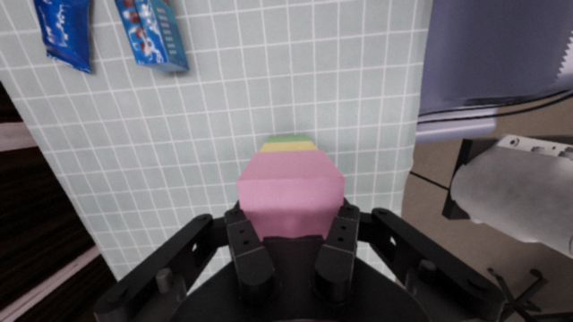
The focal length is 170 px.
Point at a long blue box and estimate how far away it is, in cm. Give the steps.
Position in the image: (154, 53)
Edges: (129, 41), (178, 28)
Size in the image = sqrt((178 - 129)^2 + (41 - 28)^2) = 51 px
Physical size ≈ 7.1 cm
Depth = focal length * physical size / size in the image = 170 * 7.1 / 51 = 23.7 cm
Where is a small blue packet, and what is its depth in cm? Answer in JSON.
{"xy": [52, 18], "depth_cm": 23.5}
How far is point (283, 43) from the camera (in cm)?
27.1
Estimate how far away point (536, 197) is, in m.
0.233
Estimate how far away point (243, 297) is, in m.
0.056
